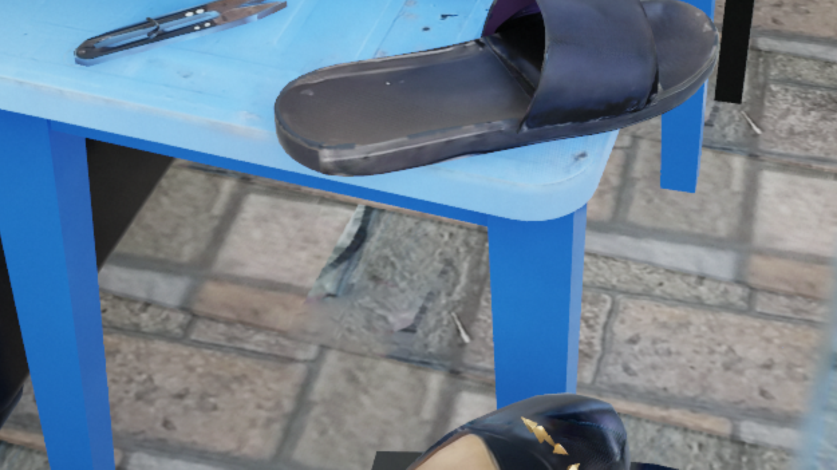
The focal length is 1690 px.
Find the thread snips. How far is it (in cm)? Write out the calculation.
Pixel: (197, 18)
Edges: (73, 54), (265, 2)
Size in the image = √((265 − 73)² + (54 − 2)²) = 199 px
Actual size ≈ 13.0 cm
Depth = focal length × actual size ÷ size in the image = 1690 × 13.0 ÷ 199 = 110.4 cm
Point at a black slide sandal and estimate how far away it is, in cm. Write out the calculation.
Pixel: (616, 67)
Edges: (274, 109), (716, 26)
Size in the image = √((716 − 274)² + (109 − 26)²) = 450 px
Actual size ≈ 28.5 cm
Depth = focal length × actual size ÷ size in the image = 1690 × 28.5 ÷ 450 = 107.0 cm
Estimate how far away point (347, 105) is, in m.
1.010
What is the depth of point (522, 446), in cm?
95.3
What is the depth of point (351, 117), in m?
1.001
